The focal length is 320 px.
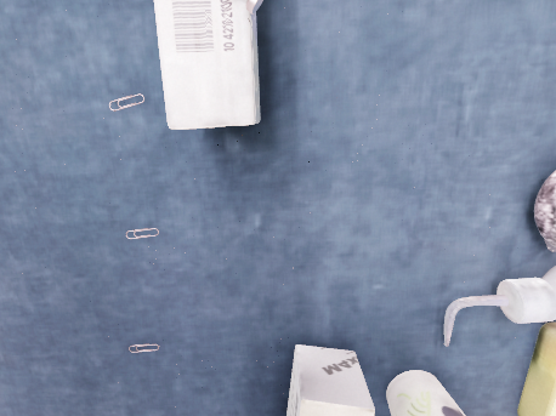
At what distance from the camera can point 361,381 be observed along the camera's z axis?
0.878ft

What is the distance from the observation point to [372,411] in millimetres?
243

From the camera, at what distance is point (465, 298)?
263 mm

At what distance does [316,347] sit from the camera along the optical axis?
0.300 m

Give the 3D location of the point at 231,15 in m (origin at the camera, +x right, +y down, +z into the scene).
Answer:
(-0.025, -0.101, 0.162)

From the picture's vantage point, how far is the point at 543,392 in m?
0.292

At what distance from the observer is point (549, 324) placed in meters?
0.293

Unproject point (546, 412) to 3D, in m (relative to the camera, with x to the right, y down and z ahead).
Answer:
(0.232, 0.176, 0.288)

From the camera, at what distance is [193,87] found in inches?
6.74

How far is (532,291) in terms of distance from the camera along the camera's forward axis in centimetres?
24.8

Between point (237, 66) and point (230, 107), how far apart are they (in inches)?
0.86

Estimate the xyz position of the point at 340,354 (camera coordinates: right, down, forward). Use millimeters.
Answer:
(55, 131, 295)

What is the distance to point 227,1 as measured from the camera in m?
0.160
